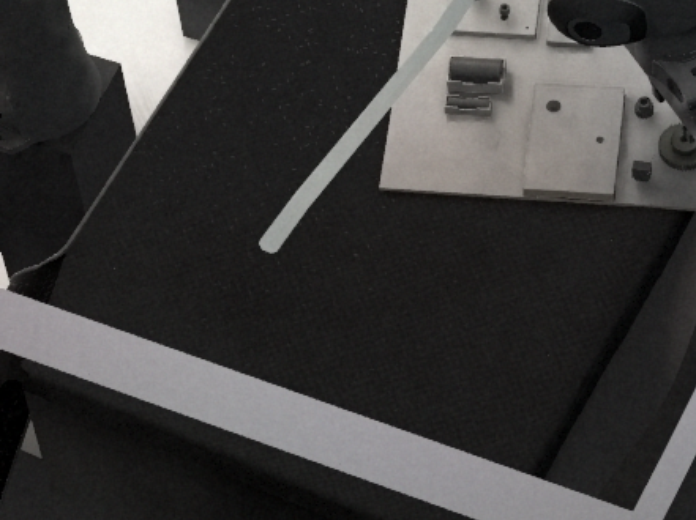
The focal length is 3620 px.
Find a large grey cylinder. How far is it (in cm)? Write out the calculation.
Location: (461, 65)
Edge pixels: (450, 70), (501, 70)
Apparent size = 501 - 450 = 51 px
Actual size ~ 6.0 cm
Depth = focal length * actual size / apparent size = 3620 * 6.0 / 51 = 425.9 cm
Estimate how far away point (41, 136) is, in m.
4.232
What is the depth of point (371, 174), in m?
4.193
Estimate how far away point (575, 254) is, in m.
4.119
